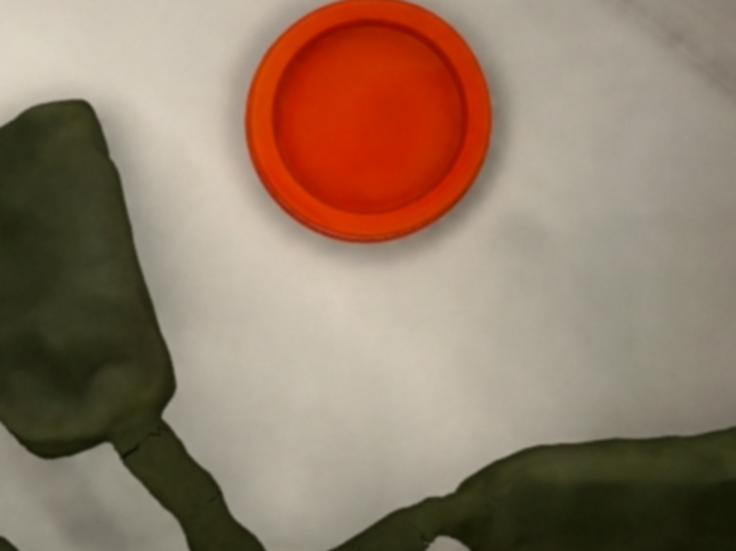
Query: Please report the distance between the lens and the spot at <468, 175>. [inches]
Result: 7.1
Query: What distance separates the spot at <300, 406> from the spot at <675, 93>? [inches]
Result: 4.2
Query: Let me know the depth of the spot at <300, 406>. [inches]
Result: 7.5
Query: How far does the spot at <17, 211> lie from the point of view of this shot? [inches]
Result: 6.4
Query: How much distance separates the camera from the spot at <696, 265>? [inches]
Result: 7.5
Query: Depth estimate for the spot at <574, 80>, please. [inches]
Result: 7.5
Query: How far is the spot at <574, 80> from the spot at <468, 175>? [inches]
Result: 1.4
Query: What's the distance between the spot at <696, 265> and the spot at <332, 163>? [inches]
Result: 3.2
